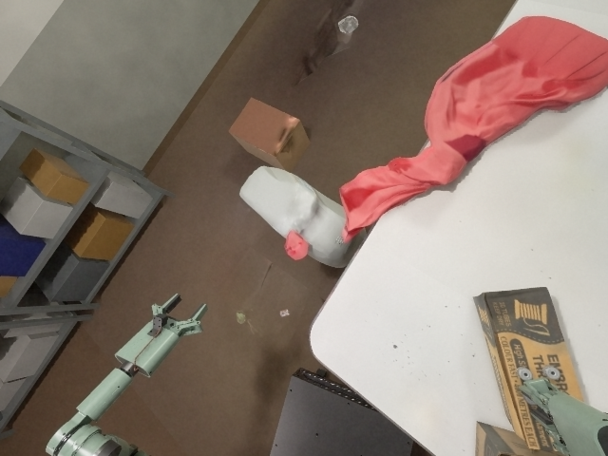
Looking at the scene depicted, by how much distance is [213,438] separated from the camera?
1.572 meters

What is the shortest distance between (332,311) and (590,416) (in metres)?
0.482

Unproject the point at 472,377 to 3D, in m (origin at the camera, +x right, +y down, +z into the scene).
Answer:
(0.388, 0.344, 0.607)

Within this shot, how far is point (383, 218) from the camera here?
2.421 ft

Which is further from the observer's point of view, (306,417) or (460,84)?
(306,417)

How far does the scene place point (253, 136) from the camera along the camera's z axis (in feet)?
5.406

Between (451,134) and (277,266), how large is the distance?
1.250 m

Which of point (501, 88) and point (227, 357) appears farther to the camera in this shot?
point (227, 357)

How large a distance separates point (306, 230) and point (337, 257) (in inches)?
7.35

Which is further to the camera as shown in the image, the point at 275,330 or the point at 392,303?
the point at 275,330

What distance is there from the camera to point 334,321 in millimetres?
712

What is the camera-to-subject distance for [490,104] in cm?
68.6

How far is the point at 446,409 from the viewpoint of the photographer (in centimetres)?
60.7

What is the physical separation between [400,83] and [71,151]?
1.960 meters

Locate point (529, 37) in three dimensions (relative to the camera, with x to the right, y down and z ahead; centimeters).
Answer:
(59.3, -50.1, 69.5)

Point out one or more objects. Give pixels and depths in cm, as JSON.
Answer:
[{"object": "red cloth", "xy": [511, 65], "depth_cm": 68.0}]

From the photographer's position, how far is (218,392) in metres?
1.623

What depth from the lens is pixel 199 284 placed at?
71.65 inches
